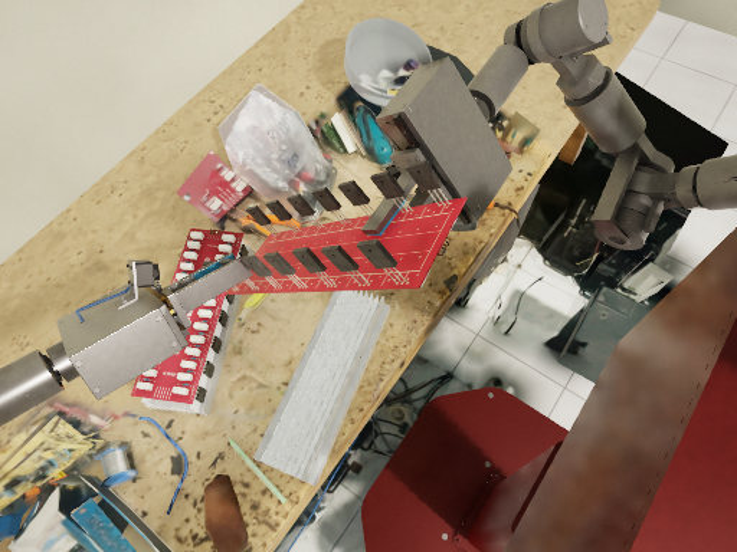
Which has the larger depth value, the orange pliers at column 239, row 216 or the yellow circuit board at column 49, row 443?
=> orange pliers
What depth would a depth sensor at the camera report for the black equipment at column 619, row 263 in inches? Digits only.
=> 61.1
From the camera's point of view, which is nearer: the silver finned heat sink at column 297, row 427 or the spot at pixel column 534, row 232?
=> silver finned heat sink at column 297, row 427
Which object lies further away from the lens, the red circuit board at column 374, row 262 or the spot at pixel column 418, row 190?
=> spot at pixel column 418, row 190
